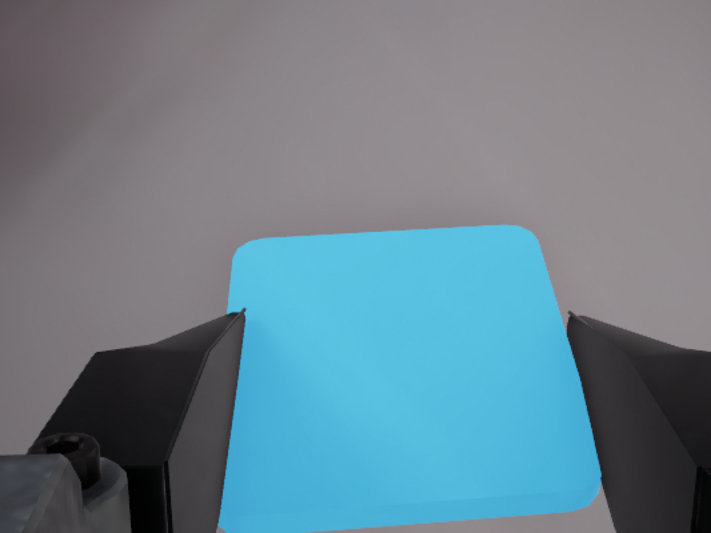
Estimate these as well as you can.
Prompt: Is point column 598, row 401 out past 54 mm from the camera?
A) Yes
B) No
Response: A

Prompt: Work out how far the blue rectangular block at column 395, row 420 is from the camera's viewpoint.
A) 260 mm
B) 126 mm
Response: B

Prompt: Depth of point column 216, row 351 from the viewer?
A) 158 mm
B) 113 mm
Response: B

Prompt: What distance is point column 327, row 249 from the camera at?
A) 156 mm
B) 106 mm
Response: A

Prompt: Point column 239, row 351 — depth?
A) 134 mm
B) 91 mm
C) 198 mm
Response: A

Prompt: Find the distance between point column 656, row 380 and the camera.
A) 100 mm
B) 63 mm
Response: A

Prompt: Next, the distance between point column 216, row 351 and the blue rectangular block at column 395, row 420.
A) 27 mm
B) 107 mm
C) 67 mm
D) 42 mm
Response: A

